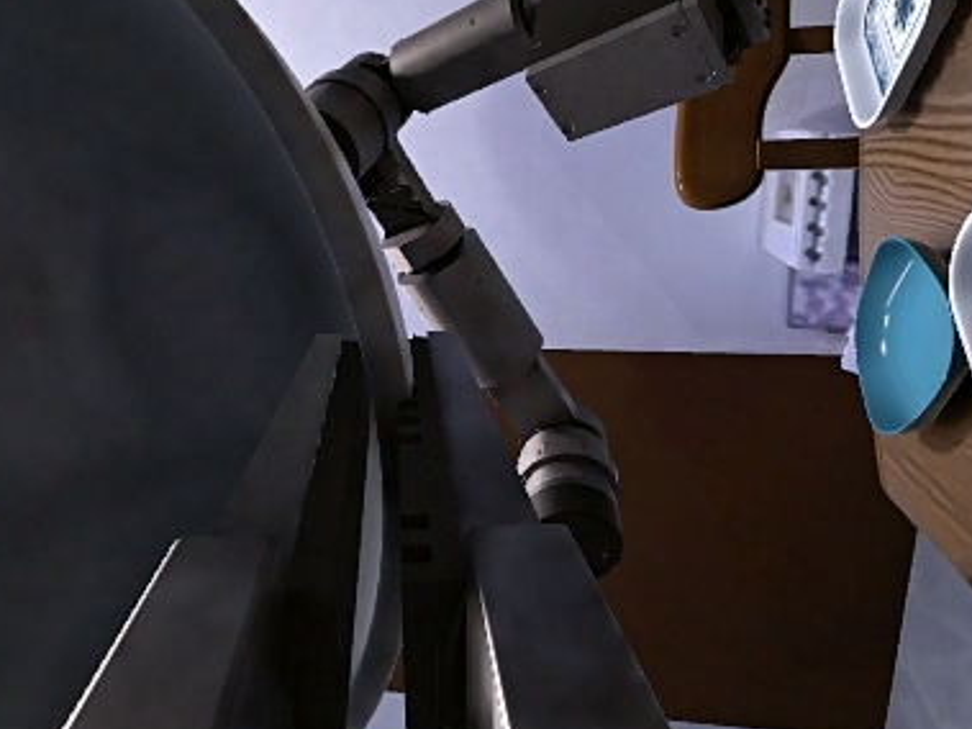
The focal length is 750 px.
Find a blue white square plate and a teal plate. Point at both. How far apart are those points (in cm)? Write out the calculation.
Blue white square plate: at (919, 1), depth ≈ 54.8 cm
Teal plate: at (906, 317), depth ≈ 56.0 cm
Gap across the image ≈ 22.9 cm
Depth gap = 56.0 − 54.8 = 1.2 cm
Straight-line distance = √(gap across the image² + depth gap²) = √(22.9² + 1.2²) = 22.9 cm
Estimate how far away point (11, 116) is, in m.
0.137
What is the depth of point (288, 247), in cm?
13.6
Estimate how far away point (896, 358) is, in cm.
57.3
